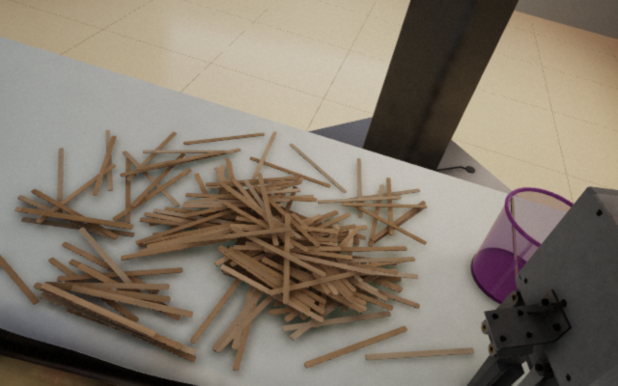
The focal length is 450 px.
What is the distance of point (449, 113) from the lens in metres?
0.943

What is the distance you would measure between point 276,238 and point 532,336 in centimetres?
24.5

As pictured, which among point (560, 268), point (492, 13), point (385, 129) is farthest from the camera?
point (385, 129)

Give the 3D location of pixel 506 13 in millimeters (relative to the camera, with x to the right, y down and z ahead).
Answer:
(354, -323, 816)

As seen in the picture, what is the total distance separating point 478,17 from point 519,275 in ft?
1.955

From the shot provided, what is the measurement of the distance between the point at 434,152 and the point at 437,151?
0.042 ft

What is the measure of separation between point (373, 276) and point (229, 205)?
16.8cm

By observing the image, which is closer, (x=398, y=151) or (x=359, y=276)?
(x=359, y=276)

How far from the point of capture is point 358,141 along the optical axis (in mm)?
1303

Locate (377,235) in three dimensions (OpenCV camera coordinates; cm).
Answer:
(7.6, 4.8, 50.8)

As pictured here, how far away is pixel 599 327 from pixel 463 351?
191mm

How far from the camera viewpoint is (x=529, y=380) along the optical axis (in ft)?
1.016

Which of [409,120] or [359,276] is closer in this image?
[359,276]

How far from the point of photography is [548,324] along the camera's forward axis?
28.9 centimetres

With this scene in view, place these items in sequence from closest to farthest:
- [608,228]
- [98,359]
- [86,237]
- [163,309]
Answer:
[608,228] < [98,359] < [163,309] < [86,237]

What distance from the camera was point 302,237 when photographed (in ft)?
1.529

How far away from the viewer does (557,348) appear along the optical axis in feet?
0.923

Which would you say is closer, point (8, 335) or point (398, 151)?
point (8, 335)

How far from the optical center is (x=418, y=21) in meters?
0.850

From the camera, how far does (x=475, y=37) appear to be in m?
0.815

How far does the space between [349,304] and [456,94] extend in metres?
0.625

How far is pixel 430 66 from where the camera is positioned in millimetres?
854

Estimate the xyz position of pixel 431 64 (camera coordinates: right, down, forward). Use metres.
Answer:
(0.229, -0.241, 0.851)
